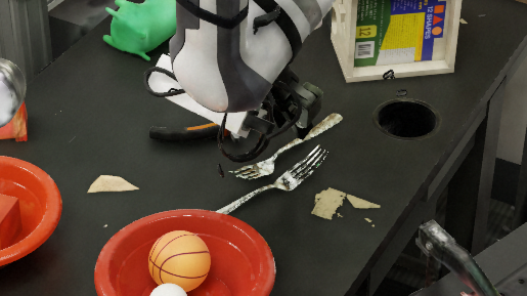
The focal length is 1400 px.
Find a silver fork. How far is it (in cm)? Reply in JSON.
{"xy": [292, 182], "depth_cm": 156.9}
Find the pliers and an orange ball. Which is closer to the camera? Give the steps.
Pliers: at (206, 130), depth ~ 162.0 cm
Orange ball: at (191, 258), depth ~ 138.9 cm
Comparison: 138.9 < 162.0
Closer to the camera: orange ball
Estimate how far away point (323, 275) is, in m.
1.458
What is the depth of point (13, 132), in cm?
161.1
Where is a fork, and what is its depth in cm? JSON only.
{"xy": [318, 129], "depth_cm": 165.1}
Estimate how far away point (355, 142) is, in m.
1.639
